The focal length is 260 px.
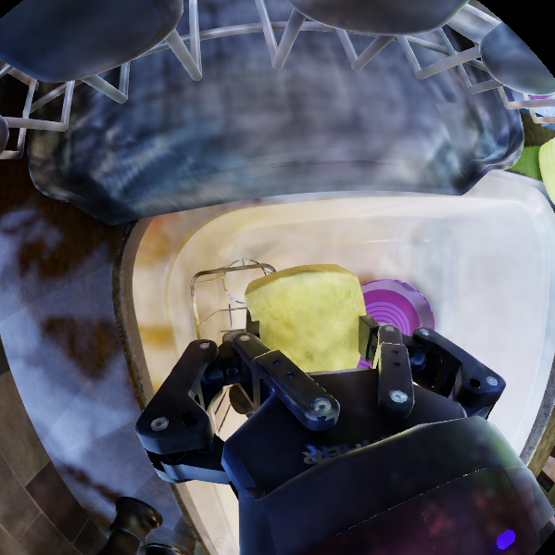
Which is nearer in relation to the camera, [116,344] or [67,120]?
[67,120]

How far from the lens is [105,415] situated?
0.135 m

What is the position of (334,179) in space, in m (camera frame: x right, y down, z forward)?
(0.026, -0.044, 0.111)

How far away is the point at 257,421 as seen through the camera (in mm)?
71

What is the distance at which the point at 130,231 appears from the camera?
0.128 m

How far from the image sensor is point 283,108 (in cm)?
10.8

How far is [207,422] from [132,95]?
0.160 metres

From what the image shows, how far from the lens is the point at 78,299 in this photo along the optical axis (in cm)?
12.8

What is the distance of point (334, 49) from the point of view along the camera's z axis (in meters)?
0.105

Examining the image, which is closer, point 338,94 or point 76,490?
point 338,94

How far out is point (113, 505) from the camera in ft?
0.472

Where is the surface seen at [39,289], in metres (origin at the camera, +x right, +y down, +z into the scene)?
(-0.162, 0.003, 0.126)

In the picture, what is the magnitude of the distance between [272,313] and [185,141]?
0.325ft

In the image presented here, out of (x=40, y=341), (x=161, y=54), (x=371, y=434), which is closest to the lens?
(x=371, y=434)

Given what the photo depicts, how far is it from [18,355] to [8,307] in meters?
0.041

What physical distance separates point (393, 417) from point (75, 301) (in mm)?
176

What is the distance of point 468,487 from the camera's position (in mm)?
21

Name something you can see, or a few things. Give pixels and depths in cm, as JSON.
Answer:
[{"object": "wire sponge holder", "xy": [219, 271], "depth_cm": 20.4}, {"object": "sink side sprayer", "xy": [122, 540], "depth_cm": 10.1}]
